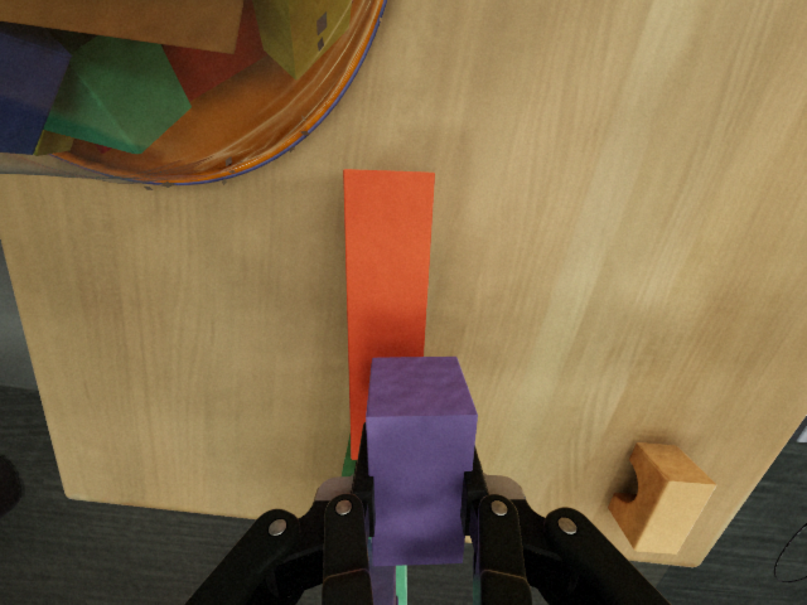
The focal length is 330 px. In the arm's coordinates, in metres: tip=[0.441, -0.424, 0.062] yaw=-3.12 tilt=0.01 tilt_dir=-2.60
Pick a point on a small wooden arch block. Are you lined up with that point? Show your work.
Small wooden arch block: pixel (662, 480)
Where the gripper would land: (414, 404)
Offset right in the image ≈ 0.184 m
Offset up in the image ≈ -0.097 m
Image right, in the arm's axes = (cos(yaw), sin(yaw)) = (cos(-3.12), sin(-3.12)) = (-1.000, -0.022)
Image up, in the arm's axes = (-sin(yaw), cos(yaw)) = (0.022, -1.000)
Move = offset right * image right + offset up * image up = 0.184 * (-1.000, -0.022) + (-0.097) * (0.022, -1.000) = (-0.186, 0.093) m
New position = tip + move = (0.441, -0.424) + (-0.186, 0.093) = (0.255, -0.331) m
Length of the move = sqrt((-0.186)^2 + 0.093^2) = 0.208 m
Lined up (within 0.02 m)? 0.208 >= 0.02, so no
